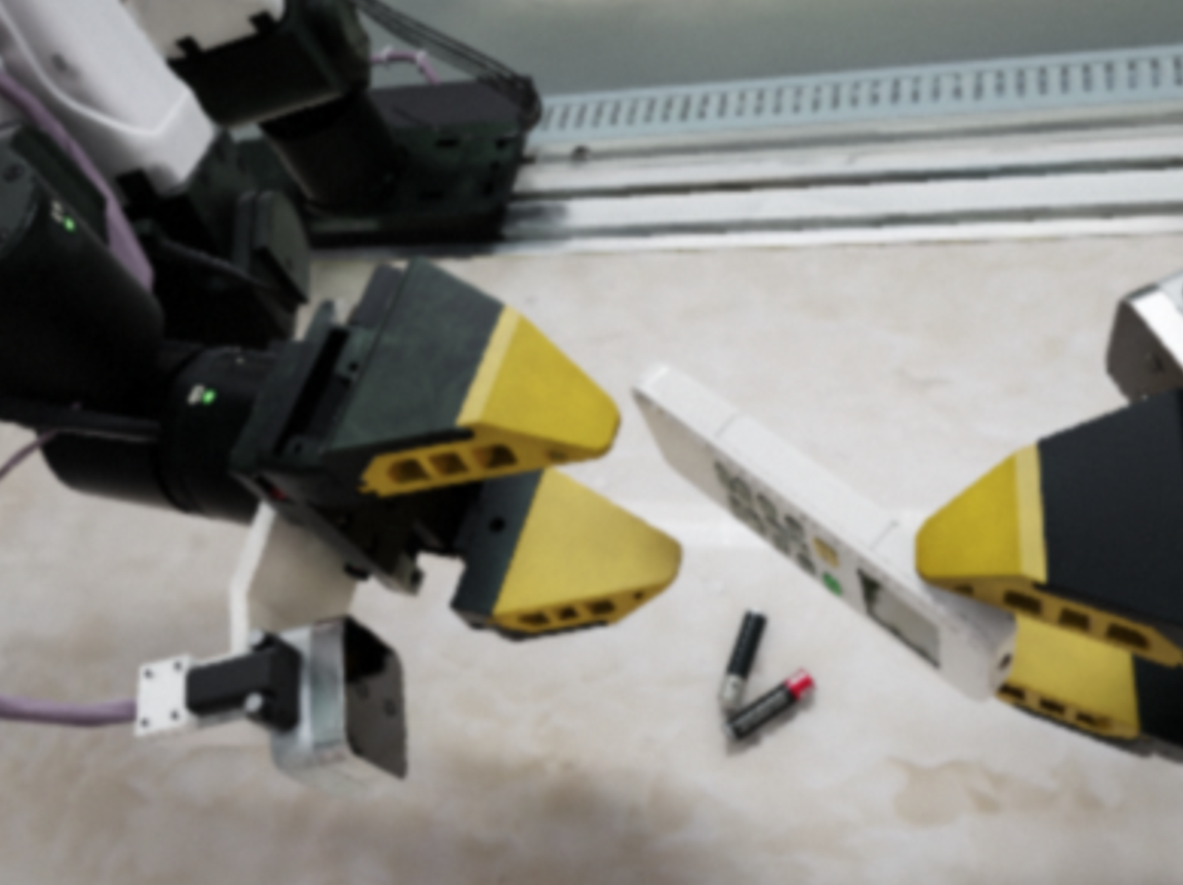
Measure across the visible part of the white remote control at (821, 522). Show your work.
Physical size: about 12.9 cm
Edge pixels: (642, 383), (1012, 670)
Size in pixels = sqrt((1012 - 642)^2 + (670 - 383)^2) = 468 px
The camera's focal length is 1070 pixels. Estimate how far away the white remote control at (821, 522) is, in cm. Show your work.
Distance from the camera = focal length * physical size / size in pixels = 1070 * 12.9 / 468 = 29.5 cm
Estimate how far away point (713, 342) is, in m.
0.546
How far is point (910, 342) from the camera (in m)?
0.516
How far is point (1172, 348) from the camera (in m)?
0.292
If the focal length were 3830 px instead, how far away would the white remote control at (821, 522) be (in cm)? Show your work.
Distance from the camera = focal length * physical size / size in pixels = 3830 * 12.9 / 468 = 105.6 cm
